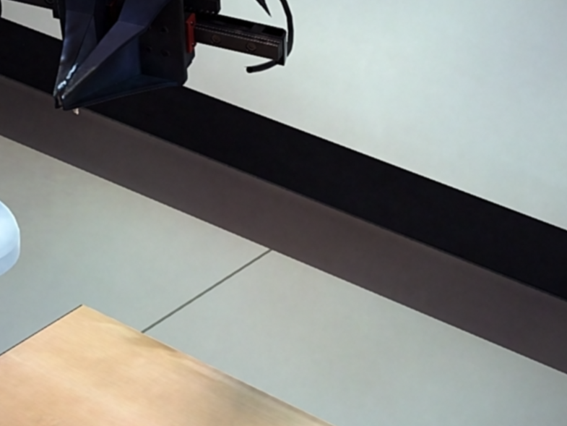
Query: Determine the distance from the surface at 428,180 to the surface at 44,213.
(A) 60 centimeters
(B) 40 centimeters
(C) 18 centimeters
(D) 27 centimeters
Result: (A)
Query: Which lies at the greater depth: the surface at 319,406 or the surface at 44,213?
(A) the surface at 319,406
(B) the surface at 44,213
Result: (B)
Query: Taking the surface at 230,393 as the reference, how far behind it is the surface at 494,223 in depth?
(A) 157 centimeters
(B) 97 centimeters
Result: (A)
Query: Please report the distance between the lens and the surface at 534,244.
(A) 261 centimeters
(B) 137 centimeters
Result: (A)
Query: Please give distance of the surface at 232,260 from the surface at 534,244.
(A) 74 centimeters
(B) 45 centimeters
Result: (B)
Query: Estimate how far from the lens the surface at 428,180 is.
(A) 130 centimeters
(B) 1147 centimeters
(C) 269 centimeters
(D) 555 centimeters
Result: (C)
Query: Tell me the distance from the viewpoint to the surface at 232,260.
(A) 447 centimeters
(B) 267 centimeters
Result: (B)
